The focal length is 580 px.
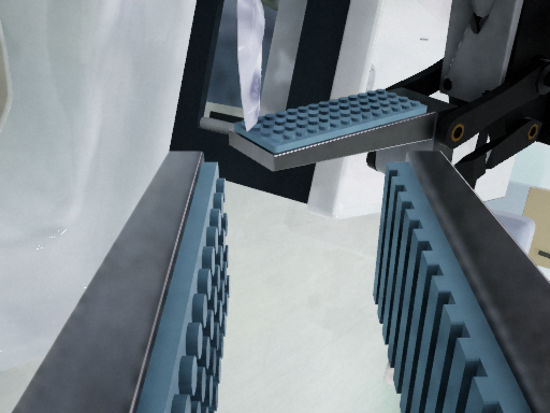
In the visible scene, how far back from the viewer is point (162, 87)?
0.404 meters

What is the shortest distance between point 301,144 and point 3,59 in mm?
282

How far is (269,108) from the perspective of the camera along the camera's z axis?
32.96 inches

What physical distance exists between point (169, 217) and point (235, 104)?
136.5 centimetres

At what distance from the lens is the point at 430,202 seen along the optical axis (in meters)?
0.066

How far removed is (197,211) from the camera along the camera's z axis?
6.5cm

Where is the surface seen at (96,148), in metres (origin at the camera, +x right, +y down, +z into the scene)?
(-0.122, -0.039, 0.395)

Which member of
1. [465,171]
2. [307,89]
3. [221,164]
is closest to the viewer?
[465,171]

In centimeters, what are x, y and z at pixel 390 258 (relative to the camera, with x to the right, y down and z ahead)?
(1.5, 0.7, 7.4)

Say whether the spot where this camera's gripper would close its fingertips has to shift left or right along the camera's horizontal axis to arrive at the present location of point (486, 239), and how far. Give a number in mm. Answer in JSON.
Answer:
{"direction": "right", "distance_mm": 17}

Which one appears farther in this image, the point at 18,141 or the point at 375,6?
the point at 375,6

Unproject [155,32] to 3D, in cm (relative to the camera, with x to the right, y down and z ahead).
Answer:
(-8.2, -11.8, 39.5)

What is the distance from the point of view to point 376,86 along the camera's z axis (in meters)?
1.125

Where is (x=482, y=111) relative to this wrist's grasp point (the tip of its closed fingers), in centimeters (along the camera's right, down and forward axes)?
(6.5, -3.6, 11.1)

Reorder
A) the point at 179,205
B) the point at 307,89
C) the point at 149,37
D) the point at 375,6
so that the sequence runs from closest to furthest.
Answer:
the point at 179,205 → the point at 149,37 → the point at 375,6 → the point at 307,89

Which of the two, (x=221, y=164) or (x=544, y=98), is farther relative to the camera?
(x=221, y=164)

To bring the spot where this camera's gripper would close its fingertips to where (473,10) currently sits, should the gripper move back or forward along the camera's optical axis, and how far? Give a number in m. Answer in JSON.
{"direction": "forward", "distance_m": 0.123}

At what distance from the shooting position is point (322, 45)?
0.749 meters

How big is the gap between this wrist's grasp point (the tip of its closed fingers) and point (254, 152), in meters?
0.085

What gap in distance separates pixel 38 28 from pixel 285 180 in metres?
0.434

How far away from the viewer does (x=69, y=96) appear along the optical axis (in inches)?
15.38

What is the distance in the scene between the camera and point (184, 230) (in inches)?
2.40

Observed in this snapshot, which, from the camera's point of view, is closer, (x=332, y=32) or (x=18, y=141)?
(x=18, y=141)

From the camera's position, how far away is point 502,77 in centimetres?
19.9

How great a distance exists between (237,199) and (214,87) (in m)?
0.709

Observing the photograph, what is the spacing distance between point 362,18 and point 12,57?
43.8cm

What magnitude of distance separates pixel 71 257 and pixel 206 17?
53.5cm
